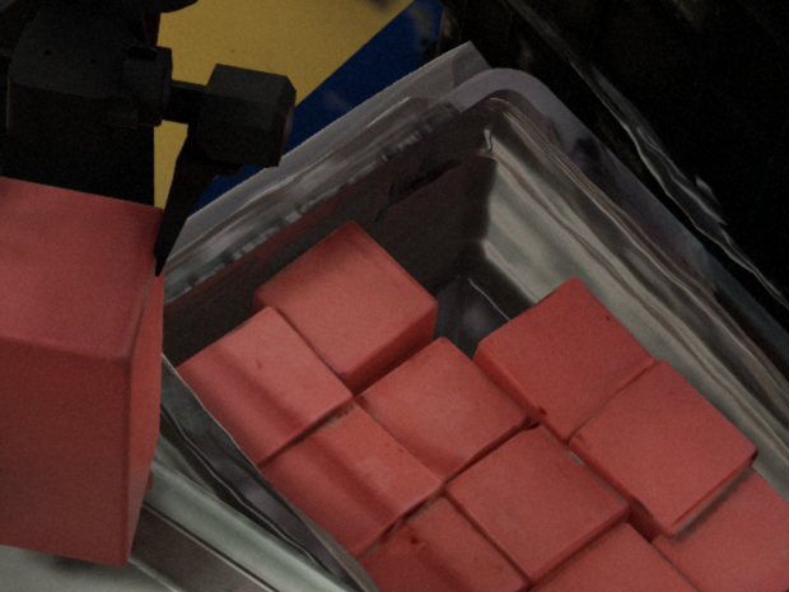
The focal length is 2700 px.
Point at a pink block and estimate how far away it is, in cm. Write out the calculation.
Pixel: (566, 500)
Edges: (495, 449), (579, 552)
Span in pixels = √((579 − 495)² + (552 − 449)²) = 133 px
Actual span ≈ 8.9 cm
Depth = focal length × actual span / span in pixels = 2700 × 8.9 / 133 = 180.7 cm
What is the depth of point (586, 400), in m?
1.786
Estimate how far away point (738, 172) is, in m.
2.051
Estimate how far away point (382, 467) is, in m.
1.746
